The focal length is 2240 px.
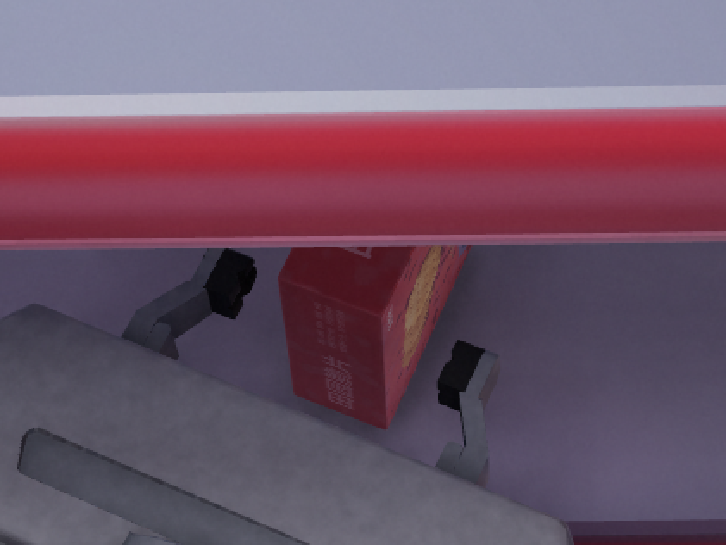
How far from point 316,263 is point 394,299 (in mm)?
27

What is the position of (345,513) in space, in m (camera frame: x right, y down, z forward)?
(-0.005, 0.073, 0.682)

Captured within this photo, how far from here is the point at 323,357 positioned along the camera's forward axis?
2.492ft

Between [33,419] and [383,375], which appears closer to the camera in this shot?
[33,419]

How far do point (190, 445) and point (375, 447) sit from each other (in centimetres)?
5.7

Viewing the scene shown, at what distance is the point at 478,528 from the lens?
67.7 cm

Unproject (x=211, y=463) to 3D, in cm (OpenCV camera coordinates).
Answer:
(-4.7, 5.9, 69.2)

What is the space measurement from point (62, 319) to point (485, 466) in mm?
143

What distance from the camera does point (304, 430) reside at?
2.280ft

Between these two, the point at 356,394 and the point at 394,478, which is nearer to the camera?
the point at 394,478

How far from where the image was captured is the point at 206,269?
0.73m

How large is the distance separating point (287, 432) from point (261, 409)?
0.01m

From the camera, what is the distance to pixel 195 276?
2.399 feet

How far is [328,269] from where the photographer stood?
2.359 ft

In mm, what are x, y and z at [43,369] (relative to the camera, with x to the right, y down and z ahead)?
(-101, 31, 709)

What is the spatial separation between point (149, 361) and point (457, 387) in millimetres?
98

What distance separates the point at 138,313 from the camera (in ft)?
2.38

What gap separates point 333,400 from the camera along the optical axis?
2.592 feet

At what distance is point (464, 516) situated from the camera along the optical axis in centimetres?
67.9

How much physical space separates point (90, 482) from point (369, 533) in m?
0.09
